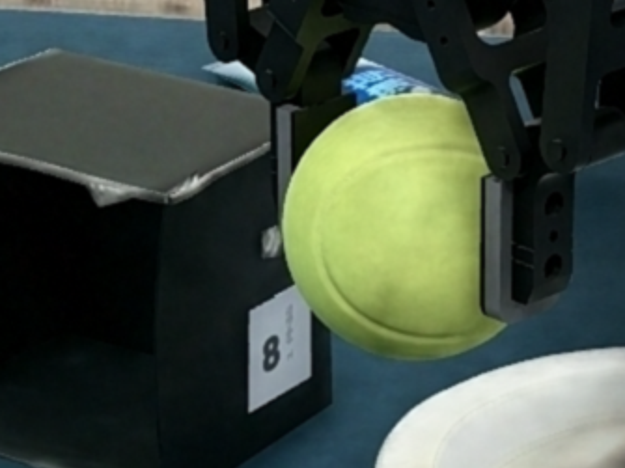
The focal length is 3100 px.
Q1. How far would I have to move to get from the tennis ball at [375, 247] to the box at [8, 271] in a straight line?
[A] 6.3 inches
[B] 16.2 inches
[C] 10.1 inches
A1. C

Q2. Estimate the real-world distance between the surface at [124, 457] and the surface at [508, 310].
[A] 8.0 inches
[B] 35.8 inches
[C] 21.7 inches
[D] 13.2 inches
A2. A

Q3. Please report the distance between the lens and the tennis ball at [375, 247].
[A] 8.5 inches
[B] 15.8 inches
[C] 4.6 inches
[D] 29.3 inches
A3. D

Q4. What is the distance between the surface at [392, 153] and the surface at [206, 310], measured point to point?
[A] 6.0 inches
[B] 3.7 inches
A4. A

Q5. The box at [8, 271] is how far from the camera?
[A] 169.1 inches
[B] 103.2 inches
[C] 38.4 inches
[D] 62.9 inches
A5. C

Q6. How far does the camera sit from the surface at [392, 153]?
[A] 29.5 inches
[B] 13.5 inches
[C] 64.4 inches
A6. A

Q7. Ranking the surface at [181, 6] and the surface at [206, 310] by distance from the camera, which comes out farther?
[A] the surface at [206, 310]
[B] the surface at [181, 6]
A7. B

